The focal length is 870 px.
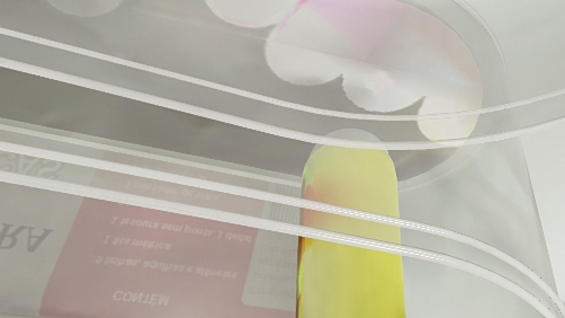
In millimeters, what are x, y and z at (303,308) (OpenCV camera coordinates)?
(3, 21, 124)

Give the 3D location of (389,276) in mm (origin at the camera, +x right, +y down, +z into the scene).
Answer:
(16, 17, 126)

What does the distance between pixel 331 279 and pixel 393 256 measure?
0.01 meters

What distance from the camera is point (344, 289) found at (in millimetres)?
121

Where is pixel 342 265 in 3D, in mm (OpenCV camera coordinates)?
(9, 15, 124)

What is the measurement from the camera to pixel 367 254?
0.13 m

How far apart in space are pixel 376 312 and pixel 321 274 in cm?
1.0

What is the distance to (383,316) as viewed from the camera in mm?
119

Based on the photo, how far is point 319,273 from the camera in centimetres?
12.5

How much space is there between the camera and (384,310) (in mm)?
120

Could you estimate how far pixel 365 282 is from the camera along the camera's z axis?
0.12m

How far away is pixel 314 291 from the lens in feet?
0.41

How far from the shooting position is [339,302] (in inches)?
4.72

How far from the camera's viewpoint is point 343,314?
118 mm
